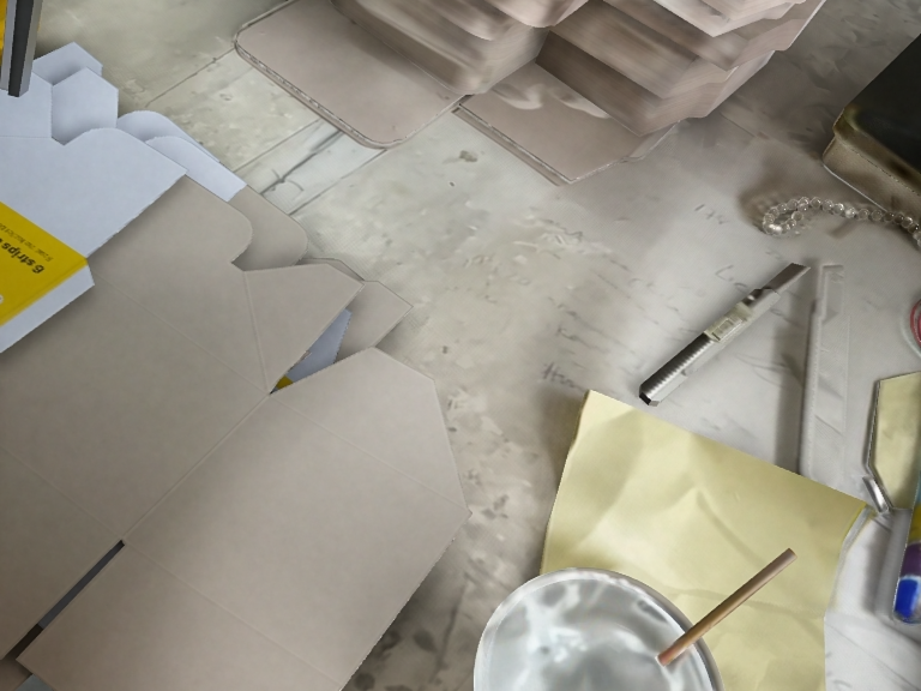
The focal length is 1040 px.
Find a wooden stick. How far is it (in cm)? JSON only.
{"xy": [694, 636], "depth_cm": 29.0}
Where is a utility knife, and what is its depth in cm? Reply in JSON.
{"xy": [711, 340], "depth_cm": 44.8}
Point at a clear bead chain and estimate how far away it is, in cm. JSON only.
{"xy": [804, 208], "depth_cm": 51.4}
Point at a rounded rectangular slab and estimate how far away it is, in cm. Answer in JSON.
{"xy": [890, 194], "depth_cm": 53.0}
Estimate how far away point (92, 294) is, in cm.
37.6
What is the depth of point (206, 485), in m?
0.34
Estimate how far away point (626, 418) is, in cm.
40.8
